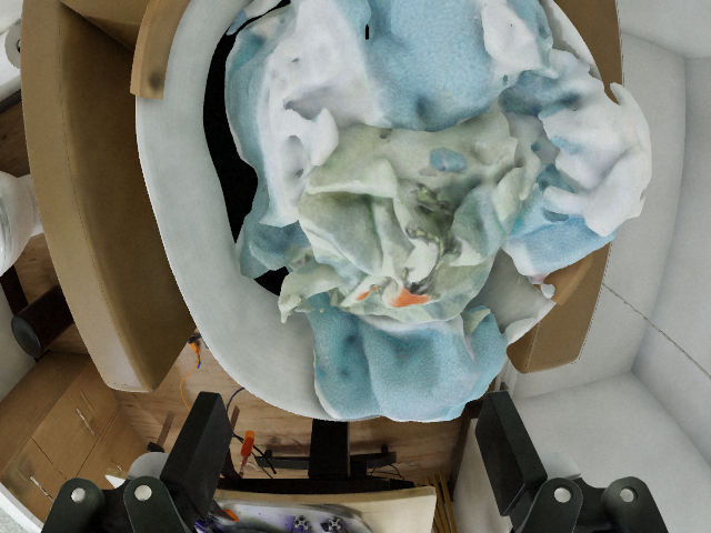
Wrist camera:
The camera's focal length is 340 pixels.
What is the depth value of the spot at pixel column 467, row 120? Maybe 25.0 centimetres.
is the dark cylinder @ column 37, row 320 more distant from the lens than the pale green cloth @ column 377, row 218 Yes
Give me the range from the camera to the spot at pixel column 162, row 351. Depth: 48.6 centimetres.
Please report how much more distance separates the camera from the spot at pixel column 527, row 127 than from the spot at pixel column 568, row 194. Roughly 4.4 centimetres.
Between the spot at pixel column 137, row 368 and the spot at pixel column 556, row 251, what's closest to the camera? The spot at pixel column 556, row 251 is closest.
